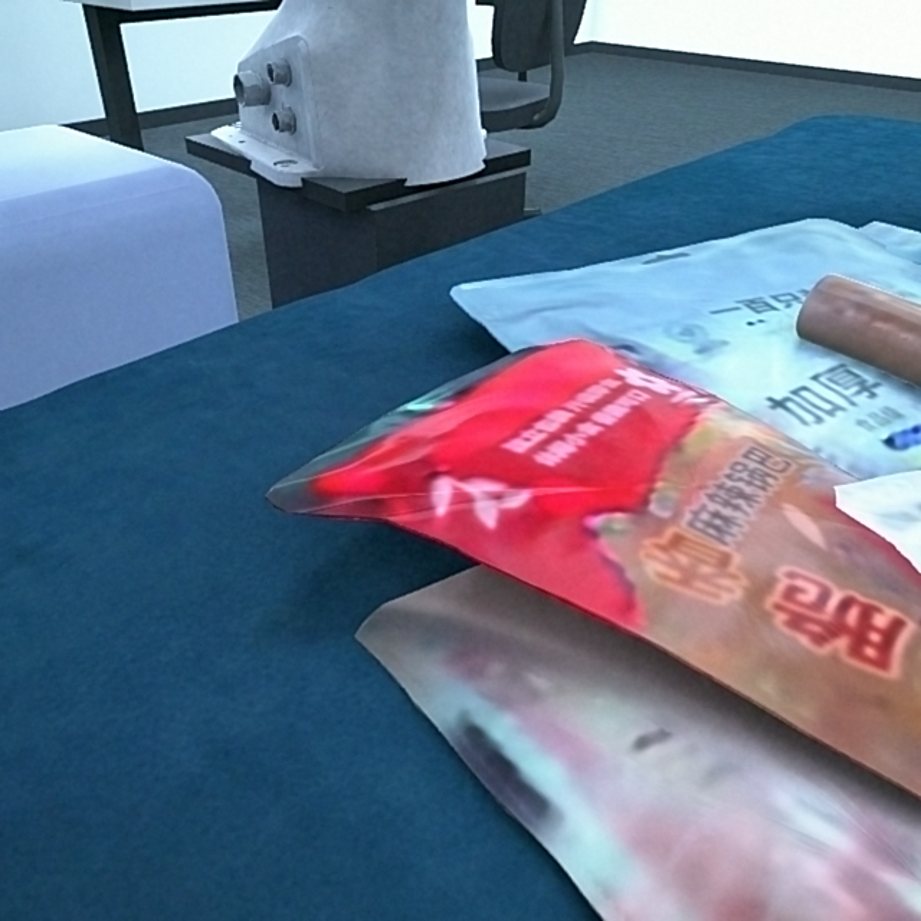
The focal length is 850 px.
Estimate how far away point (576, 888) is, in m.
0.163
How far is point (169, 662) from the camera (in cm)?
21.1
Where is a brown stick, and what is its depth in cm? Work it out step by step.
Location: (851, 333)
Edge pixels: (855, 361), (884, 290)
Apparent span = sqrt((884 - 855)^2 + (361 - 290)^2) = 77 px
True span: about 2.7 cm
Depth = focal length * true span / apparent span = 850 * 2.7 / 77 = 29.8 cm
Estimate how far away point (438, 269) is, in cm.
44.1
